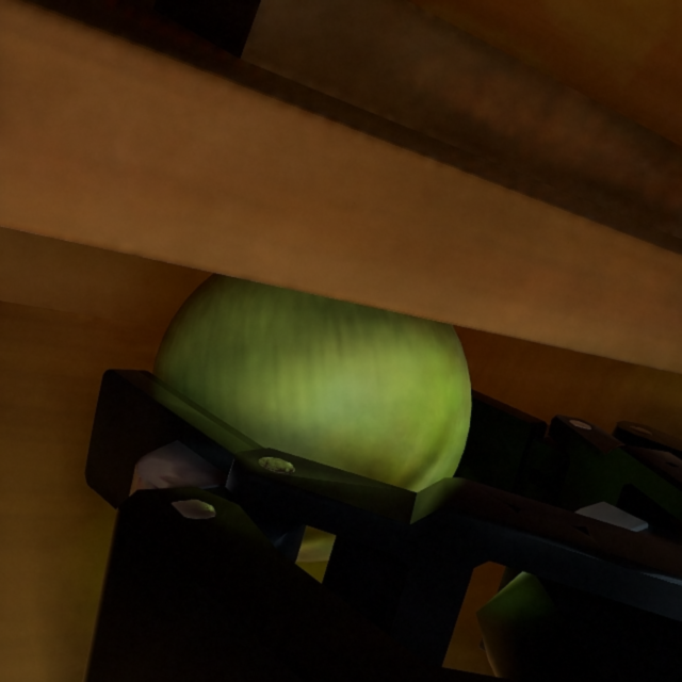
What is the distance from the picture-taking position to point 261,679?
66mm

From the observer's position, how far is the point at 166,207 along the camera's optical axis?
0.073 metres

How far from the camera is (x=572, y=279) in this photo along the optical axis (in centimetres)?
10.5

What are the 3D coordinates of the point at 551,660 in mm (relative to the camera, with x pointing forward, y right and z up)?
(89, 24, -36)

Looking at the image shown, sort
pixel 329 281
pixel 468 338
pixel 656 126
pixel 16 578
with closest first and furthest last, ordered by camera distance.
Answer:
pixel 656 126
pixel 329 281
pixel 16 578
pixel 468 338

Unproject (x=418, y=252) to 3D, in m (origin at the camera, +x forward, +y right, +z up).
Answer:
(0.090, 0.009, 0.010)

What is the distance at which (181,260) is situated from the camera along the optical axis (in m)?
0.076

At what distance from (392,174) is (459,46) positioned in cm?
4.7

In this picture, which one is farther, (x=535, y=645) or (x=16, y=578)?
(x=16, y=578)

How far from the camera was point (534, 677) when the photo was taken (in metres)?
0.091

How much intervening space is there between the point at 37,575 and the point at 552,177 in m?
0.112

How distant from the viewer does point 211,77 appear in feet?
0.227

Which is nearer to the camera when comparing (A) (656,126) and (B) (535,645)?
(A) (656,126)

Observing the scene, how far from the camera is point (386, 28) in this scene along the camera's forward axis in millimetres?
113

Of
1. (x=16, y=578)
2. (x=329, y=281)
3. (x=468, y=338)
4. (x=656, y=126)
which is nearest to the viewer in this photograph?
(x=656, y=126)

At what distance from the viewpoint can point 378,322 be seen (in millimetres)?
136

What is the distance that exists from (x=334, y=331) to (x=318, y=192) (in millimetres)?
55

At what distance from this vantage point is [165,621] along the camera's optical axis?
0.075 meters

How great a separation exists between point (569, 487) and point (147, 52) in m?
0.123

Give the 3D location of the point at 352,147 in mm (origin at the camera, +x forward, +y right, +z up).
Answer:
(79, 1, 19)

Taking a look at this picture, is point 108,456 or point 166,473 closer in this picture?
point 166,473
